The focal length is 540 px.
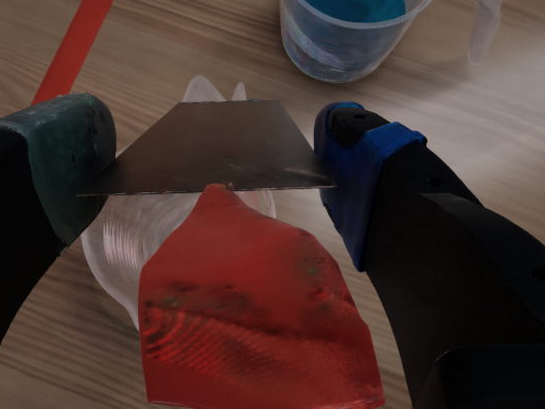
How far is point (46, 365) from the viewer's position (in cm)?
33.3

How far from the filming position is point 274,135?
0.470 ft

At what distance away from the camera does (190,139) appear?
14.0 centimetres

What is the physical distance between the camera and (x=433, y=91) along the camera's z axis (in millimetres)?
368

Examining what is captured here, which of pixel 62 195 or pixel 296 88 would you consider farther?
pixel 296 88

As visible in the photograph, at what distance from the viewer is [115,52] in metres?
0.373

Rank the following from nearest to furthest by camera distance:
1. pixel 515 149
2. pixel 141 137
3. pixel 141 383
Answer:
pixel 141 137 → pixel 141 383 → pixel 515 149

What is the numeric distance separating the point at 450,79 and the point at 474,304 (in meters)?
0.333

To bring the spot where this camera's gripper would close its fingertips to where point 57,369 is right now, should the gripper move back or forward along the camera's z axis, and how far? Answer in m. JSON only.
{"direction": "forward", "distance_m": 0.210}

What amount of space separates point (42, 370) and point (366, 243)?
0.965 ft

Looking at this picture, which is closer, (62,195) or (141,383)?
(62,195)

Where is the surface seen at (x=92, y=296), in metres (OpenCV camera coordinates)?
(-0.113, 0.058, 0.341)

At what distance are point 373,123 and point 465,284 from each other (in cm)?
3.8

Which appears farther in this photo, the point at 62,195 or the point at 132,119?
the point at 132,119

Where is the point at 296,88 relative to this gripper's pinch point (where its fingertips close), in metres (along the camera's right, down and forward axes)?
(0.028, -0.055, 0.245)

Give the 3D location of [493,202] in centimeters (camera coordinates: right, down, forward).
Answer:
(14.4, -0.1, 35.3)

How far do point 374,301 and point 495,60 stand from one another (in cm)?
18.5

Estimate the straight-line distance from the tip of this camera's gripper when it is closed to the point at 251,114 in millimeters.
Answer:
68

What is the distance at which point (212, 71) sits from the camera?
371mm

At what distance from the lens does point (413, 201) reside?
0.083 m

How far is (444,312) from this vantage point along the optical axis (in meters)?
0.076

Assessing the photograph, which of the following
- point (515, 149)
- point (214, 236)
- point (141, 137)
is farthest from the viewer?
point (515, 149)

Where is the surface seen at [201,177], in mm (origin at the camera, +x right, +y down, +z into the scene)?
(-13, -5, 100)

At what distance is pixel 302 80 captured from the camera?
369 millimetres

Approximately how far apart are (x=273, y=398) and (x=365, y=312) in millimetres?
313

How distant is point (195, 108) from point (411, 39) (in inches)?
8.67

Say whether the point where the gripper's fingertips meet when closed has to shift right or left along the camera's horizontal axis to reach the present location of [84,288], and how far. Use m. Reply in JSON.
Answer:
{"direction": "left", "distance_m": 0.106}
